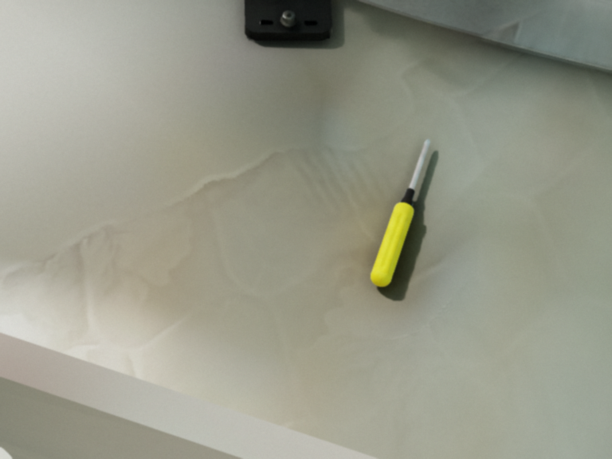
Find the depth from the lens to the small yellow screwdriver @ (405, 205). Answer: About 38.2 inches from the camera.
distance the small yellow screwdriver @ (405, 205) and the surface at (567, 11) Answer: roughly 9.5 inches
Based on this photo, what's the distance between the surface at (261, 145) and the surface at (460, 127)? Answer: The distance is about 6.0 inches.
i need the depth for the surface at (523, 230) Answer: Looks like 38.5 inches.
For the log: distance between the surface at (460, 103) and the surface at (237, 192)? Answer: That's roughly 7.6 inches.
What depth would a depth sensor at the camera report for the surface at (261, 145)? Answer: Its depth is about 39.9 inches.
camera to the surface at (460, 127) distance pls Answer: Its depth is about 40.6 inches.
